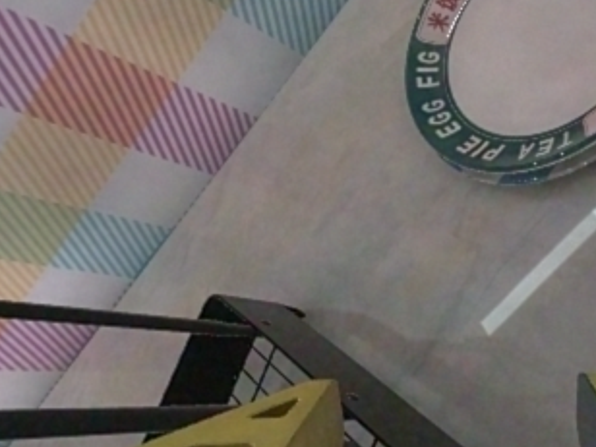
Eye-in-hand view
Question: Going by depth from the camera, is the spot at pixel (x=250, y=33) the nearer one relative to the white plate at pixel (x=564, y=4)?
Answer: no

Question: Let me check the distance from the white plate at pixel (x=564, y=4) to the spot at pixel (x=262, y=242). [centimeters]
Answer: Around 33.1 centimeters.

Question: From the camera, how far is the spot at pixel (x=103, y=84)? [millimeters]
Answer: Its depth is about 543 millimeters.

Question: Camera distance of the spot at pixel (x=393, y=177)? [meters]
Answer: 0.382 meters or so.

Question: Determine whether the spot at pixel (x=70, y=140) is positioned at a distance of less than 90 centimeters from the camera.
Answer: yes

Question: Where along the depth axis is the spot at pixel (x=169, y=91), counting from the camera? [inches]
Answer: Maybe 22.0 inches.

